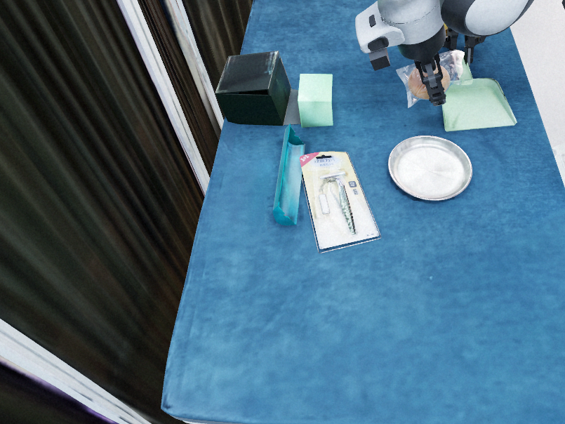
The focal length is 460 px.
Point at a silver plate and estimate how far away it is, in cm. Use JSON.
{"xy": [450, 173], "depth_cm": 77.7}
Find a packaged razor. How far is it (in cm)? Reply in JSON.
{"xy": [327, 200], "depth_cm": 74.6}
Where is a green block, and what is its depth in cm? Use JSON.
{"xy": [316, 109], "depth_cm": 83.1}
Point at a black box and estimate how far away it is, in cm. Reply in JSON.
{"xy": [253, 82], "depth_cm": 82.7}
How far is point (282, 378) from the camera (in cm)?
59.8
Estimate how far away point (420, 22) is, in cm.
62.6
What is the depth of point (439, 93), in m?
0.738
